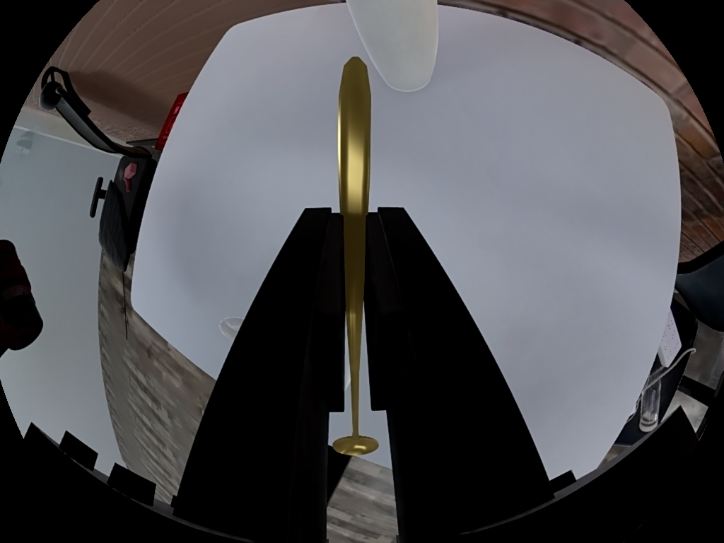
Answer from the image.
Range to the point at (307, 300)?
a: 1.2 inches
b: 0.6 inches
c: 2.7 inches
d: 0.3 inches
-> a
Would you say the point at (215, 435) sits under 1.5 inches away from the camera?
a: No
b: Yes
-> b
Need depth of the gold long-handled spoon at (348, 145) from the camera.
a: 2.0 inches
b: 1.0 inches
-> a
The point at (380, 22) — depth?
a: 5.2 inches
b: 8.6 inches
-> a
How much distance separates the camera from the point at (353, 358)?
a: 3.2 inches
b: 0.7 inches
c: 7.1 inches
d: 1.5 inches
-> a
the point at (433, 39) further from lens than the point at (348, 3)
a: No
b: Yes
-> b
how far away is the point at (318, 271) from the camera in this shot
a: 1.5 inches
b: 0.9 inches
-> a
